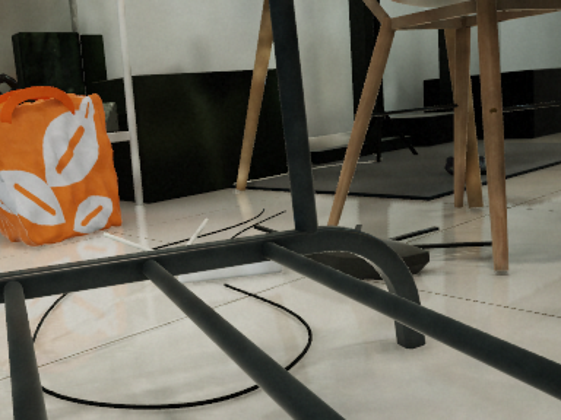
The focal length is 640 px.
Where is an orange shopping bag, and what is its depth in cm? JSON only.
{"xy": [46, 148], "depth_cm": 146.2}
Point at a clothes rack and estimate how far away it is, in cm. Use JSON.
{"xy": [284, 253], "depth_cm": 56.3}
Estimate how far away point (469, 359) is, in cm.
63.1
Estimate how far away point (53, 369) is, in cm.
69.8
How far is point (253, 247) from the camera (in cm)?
60.2
